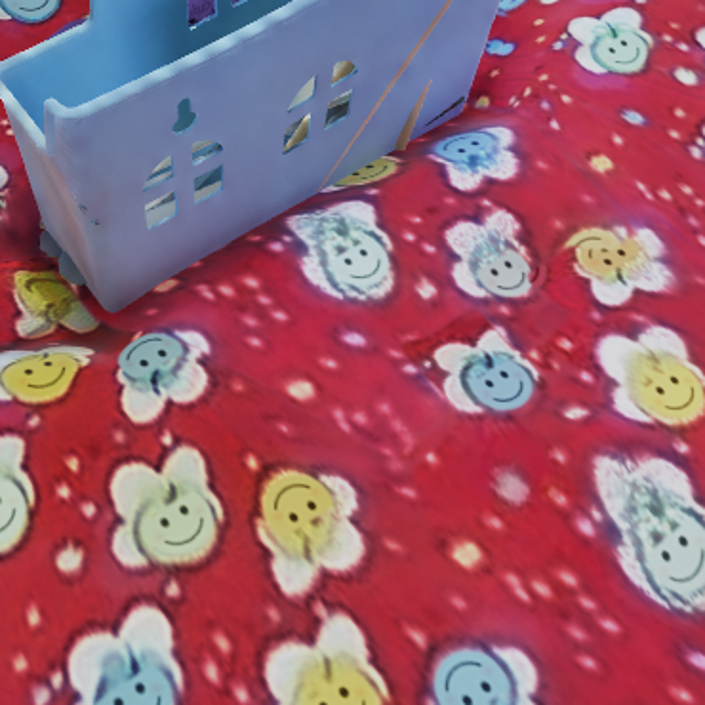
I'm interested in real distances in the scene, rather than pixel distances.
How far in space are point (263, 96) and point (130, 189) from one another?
5.5cm

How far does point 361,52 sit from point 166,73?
0.322 feet

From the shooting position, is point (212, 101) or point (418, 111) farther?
point (418, 111)

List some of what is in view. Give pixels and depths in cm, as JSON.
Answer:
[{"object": "light blue utensil holder", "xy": [183, 63], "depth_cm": 34.3}]

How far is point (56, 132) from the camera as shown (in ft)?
1.141

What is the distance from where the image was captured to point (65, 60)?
1.308ft

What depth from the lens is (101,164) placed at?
14.18 inches

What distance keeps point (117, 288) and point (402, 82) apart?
5.40 inches

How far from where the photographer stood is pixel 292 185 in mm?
460

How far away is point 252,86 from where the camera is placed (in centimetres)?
38.2

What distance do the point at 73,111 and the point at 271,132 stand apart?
100 millimetres

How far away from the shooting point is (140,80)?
33.8 cm

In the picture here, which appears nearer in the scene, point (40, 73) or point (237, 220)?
point (40, 73)

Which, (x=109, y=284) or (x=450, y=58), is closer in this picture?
(x=109, y=284)

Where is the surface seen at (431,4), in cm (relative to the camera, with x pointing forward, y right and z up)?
(42.6, 2.9, 12.7)

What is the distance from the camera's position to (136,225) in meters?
0.403

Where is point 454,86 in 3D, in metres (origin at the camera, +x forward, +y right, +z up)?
(0.494, 0.043, 0.112)

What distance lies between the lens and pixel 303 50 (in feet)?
1.269
